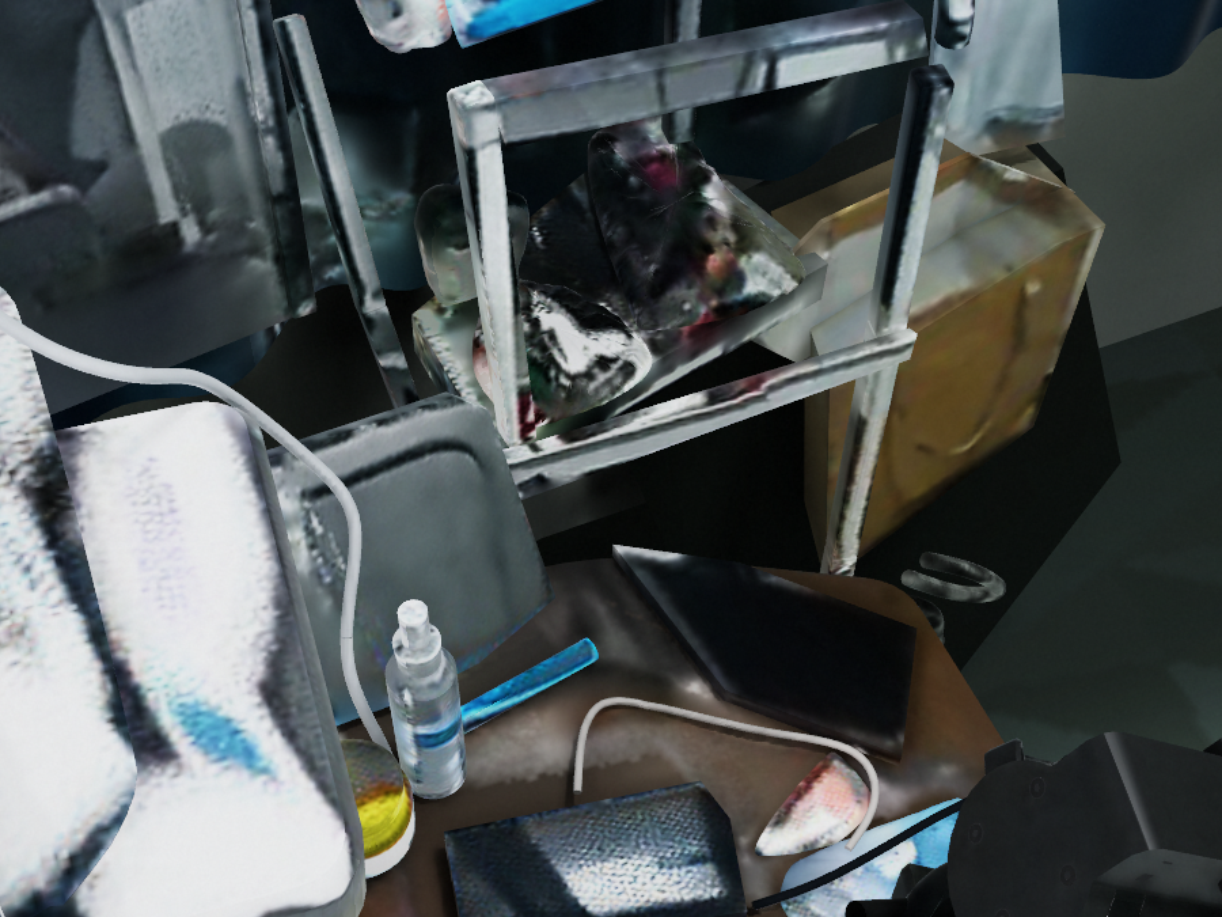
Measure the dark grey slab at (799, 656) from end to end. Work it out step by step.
Physical size ≈ 13.5 cm
Opposite edges: (645, 598), (908, 697)
Size in the image = √((908 − 645)² + (697 − 598)²) = 281 px
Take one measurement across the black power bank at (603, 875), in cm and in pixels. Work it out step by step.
Physical size ≈ 12.2 cm
Opposite edges: (456, 903), (735, 850)
Size in the image = √((735 − 456)² + (903 − 850)²) = 284 px
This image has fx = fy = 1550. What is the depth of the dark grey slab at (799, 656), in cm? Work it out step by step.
Distance = focal length × physical size / size in the image = 1550 × 13.5 / 281 = 74.5 cm
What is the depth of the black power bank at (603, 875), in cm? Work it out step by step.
Distance = focal length × physical size / size in the image = 1550 × 12.2 / 284 = 66.6 cm
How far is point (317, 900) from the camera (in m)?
0.45
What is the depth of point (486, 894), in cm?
65.6
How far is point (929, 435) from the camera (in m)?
1.05
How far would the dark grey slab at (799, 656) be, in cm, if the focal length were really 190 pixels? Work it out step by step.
Distance = focal length × physical size / size in the image = 190 × 13.5 / 281 = 9.1 cm
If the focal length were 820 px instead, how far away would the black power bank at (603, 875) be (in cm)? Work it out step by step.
Distance = focal length × physical size / size in the image = 820 × 12.2 / 284 = 35.2 cm
